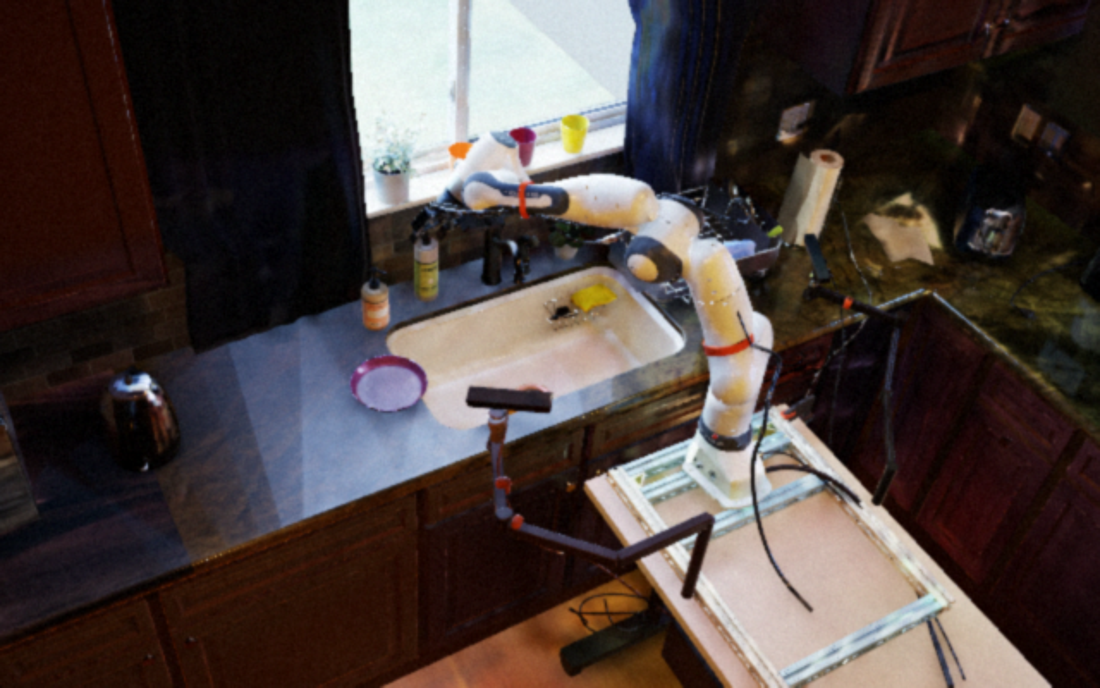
Operator: Hey, how wide's the purple plate? Measure in meters. Digits only.
Robot: 0.19
Operator: How much distance separates the camera from the kitchen container at pixel (989, 217)? Measure in meters. Digits only.
Robot: 3.10
Operator: Would a 0.3 m slot accommodate the dark glossy container at pixel (157, 429) widthwise?
Robot: yes
Operator: How far is it from the beige napkin at pixel (904, 238) over to the paper towel roll at pixel (824, 169)? Measure in meters. Digits only.
Robot: 0.43
